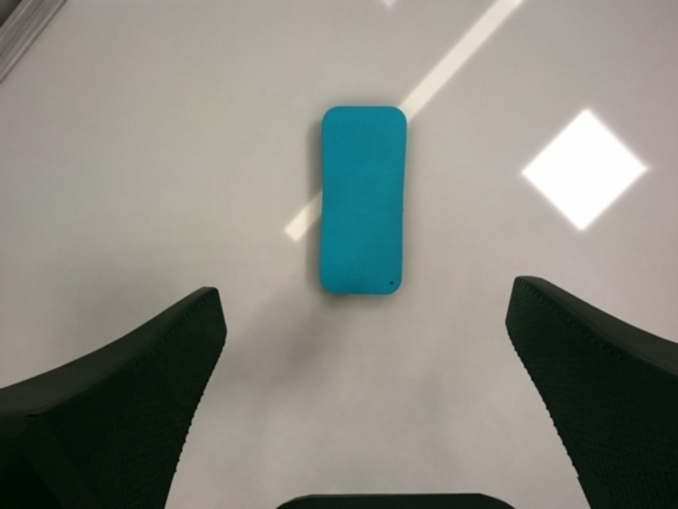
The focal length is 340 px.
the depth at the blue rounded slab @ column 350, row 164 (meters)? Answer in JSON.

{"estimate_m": 0.196}

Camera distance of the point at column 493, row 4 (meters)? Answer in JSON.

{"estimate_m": 0.201}

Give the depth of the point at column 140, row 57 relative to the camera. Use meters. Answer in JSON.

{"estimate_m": 0.214}

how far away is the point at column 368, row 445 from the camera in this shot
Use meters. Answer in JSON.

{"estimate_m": 0.229}

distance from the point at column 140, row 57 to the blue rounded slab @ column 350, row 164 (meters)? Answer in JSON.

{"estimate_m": 0.151}

